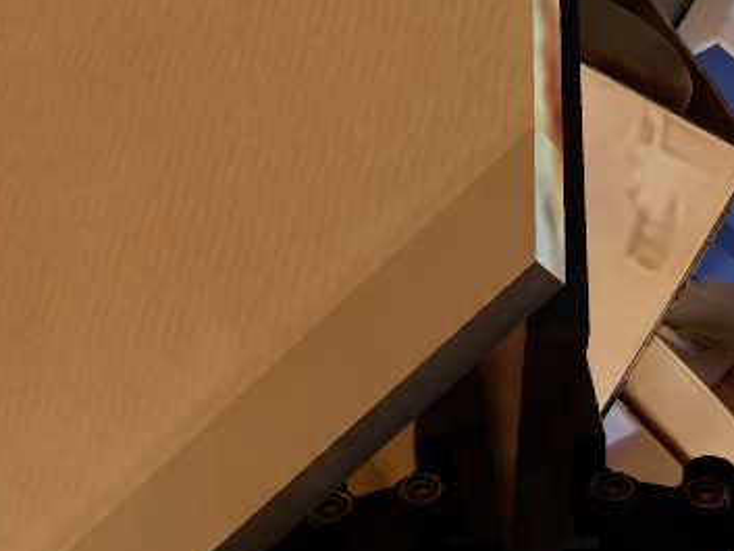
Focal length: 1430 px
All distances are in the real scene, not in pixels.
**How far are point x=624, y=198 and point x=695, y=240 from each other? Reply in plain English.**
Straight line: 4.2 centimeters.

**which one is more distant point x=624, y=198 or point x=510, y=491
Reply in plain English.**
Point x=624, y=198, I'd say.

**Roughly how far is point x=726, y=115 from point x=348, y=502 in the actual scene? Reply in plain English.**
Somewhere around 63.4 centimeters.

